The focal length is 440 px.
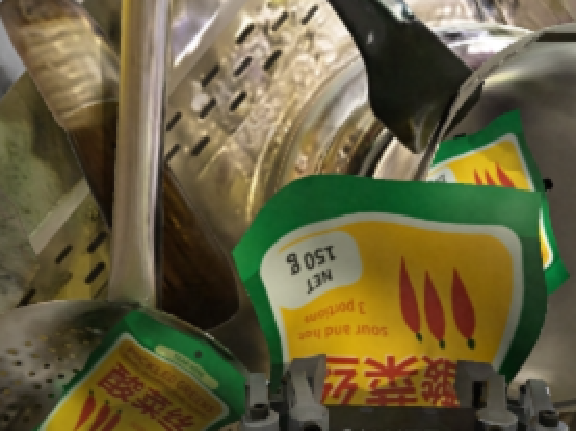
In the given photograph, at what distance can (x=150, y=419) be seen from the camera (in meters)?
0.396

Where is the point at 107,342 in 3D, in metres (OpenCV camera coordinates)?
(-0.141, 0.110, 0.387)

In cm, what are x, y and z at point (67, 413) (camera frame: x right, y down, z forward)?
(-18.6, 17.9, 40.6)

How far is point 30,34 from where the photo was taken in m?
0.368

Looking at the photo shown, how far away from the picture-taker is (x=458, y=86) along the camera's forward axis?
0.278 metres

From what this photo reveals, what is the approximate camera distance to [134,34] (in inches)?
11.96

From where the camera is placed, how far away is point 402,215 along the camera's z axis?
0.186 metres

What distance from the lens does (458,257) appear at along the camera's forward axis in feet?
0.595

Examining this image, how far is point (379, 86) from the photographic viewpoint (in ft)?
0.956

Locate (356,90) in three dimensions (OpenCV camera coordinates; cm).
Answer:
(7.2, -10.7, 43.1)

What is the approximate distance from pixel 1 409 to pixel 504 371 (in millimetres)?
404

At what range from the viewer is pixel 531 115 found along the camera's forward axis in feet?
1.343

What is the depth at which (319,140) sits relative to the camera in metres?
0.431
